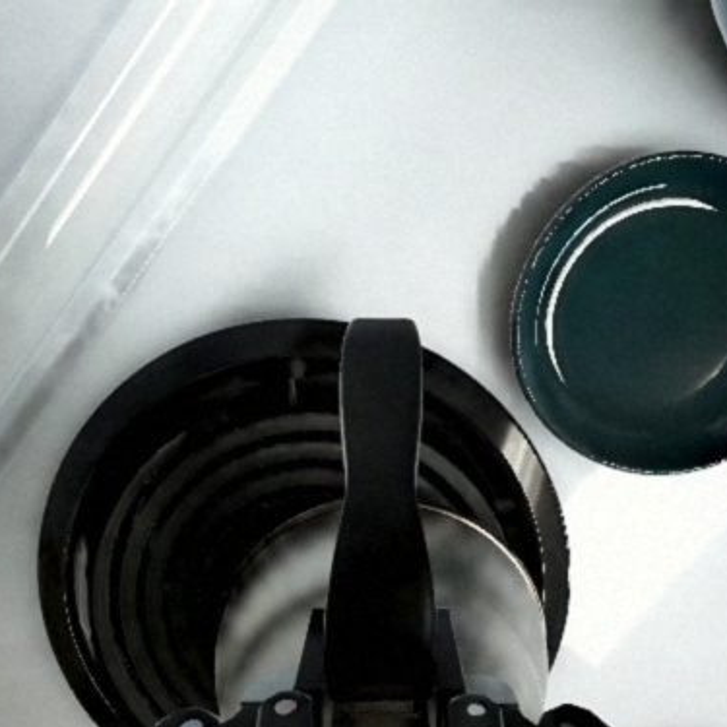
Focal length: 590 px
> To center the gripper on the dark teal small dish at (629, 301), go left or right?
right
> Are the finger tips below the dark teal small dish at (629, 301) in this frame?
yes
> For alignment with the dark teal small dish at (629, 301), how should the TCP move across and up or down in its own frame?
right by 0.106 m, up by 0.096 m
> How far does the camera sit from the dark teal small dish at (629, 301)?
0.253 m
